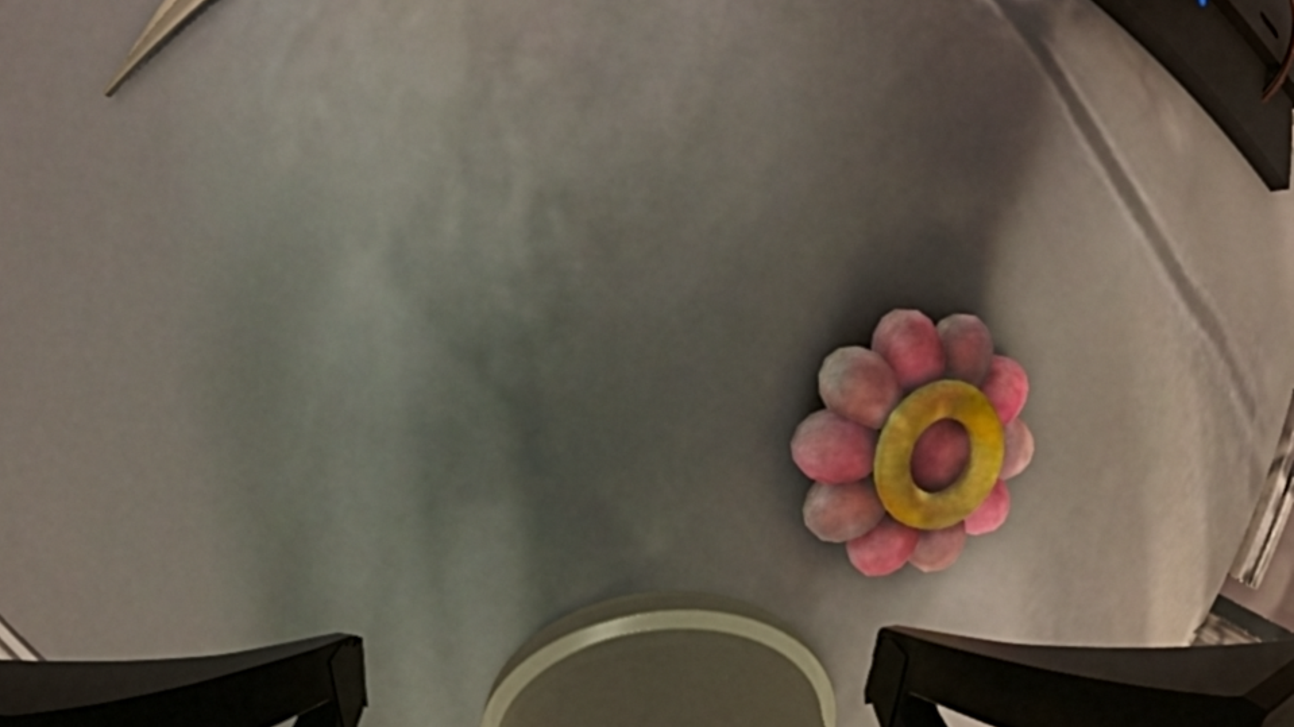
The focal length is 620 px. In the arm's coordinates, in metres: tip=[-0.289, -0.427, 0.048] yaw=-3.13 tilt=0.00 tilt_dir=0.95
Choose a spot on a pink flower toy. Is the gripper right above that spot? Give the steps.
Pink flower toy: at (923, 410)
Where the gripper would land: (614, 552)
Gap right in the picture ≈ 0.069 m
Gap up in the picture ≈ 0.040 m
Picture right, in the arm's axes = (cos(yaw), sin(yaw)) = (cos(-3.13), sin(-3.13)) = (-1.000, -0.012)
Picture up, in the arm's axes = (-sin(yaw), cos(yaw)) = (0.012, -1.000)
Move = gap right * picture right + gap up * picture up = 0.069 * (-1.000, -0.012) + 0.040 * (0.012, -1.000) = (-0.069, -0.041) m
New position = tip + move = (-0.289, -0.427) + (-0.069, -0.041) = (-0.358, -0.468) m
Length of the move = sqrt((-0.069)^2 + (-0.041)^2) = 0.080 m
Lined up (within 0.02 m)? 0.080 >= 0.02, so no
